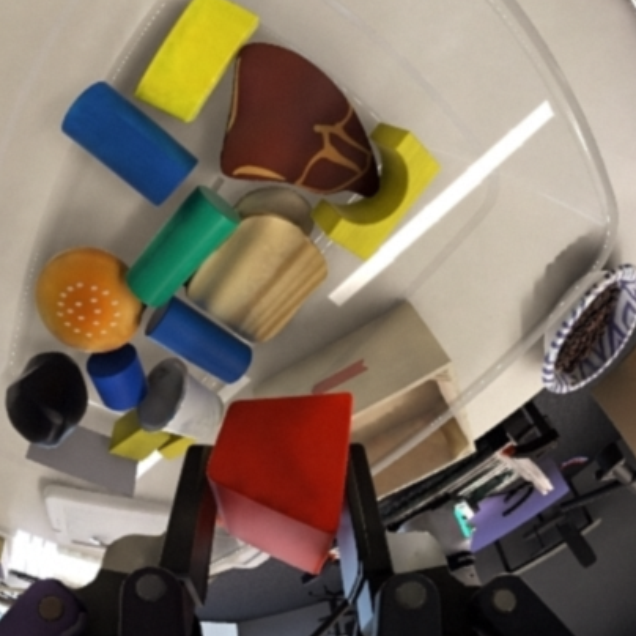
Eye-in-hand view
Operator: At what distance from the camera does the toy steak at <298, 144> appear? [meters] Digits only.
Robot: 0.155
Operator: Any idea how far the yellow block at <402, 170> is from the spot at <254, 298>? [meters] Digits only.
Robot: 0.105
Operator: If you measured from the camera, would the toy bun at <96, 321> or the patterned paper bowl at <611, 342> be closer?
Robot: toy bun
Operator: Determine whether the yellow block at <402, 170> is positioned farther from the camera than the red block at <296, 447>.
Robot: yep
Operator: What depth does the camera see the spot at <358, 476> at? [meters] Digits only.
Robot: 0.077
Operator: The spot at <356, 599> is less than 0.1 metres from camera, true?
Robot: yep
